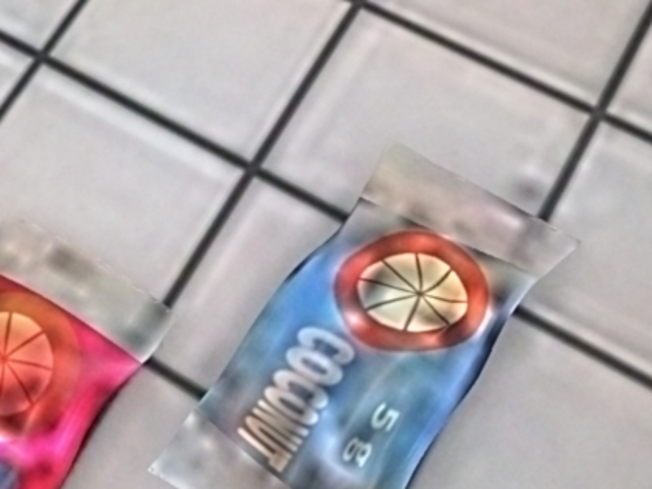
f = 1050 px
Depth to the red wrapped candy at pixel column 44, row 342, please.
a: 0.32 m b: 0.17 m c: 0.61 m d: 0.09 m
b
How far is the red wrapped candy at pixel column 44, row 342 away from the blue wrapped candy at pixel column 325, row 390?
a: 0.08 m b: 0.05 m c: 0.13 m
b
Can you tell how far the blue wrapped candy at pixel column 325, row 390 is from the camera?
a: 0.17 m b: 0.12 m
a
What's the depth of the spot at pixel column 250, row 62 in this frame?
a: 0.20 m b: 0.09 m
a
